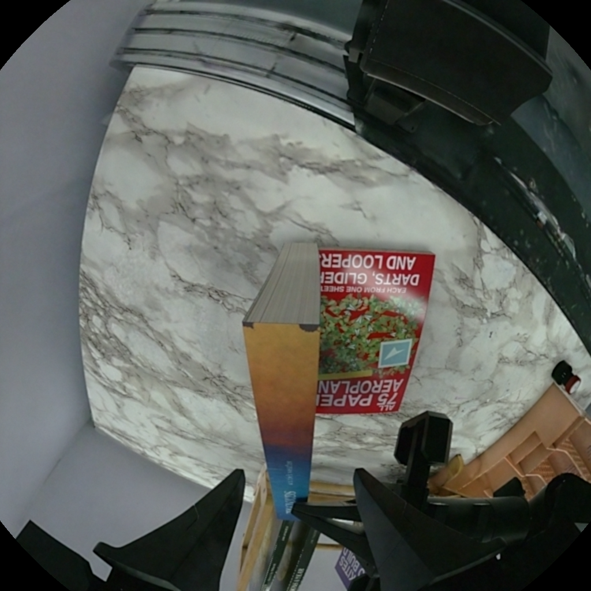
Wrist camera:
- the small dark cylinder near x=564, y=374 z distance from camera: 0.237 meters
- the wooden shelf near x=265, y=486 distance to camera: 0.279 meters
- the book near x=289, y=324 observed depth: 0.086 meters
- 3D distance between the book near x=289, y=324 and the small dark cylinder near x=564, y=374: 0.482 meters
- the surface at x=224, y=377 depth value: 0.304 meters
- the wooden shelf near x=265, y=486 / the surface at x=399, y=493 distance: 0.231 meters
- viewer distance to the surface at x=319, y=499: 0.271 meters
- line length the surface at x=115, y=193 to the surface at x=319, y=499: 0.461 meters
